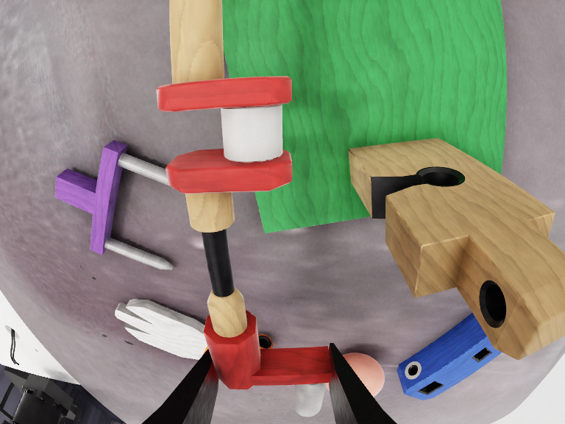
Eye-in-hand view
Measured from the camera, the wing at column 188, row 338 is 18.6 centimeters away.
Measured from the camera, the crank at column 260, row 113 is 5.7 centimeters away.
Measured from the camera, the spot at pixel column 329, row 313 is 18.9 centimeters away.
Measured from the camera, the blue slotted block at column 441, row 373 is 19.4 centimeters away.
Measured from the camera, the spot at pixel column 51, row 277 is 17.6 centimeters away.
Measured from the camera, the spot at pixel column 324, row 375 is 9.9 centimeters away.
